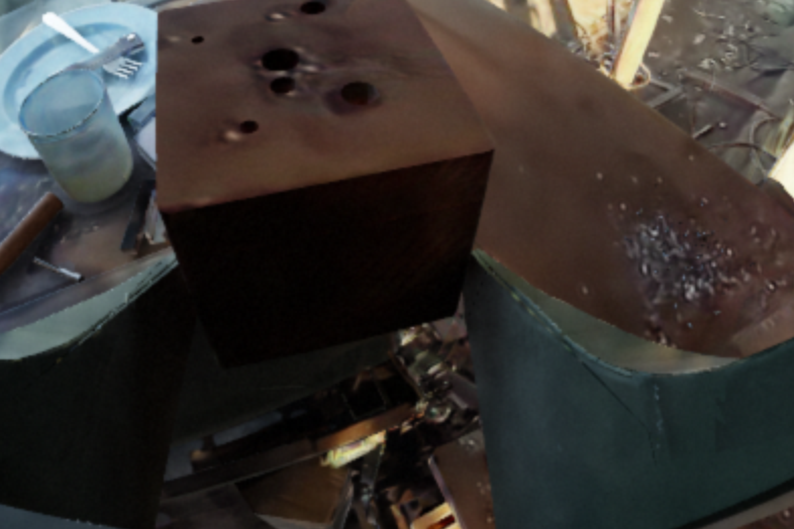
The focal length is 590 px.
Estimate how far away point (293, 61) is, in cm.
13.5
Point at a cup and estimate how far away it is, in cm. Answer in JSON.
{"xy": [57, 116], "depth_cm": 44.7}
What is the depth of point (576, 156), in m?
0.247
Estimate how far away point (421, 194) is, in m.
0.114
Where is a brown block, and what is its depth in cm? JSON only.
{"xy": [348, 229], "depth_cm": 11.6}
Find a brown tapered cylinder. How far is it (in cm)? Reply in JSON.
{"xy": [33, 223], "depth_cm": 42.4}
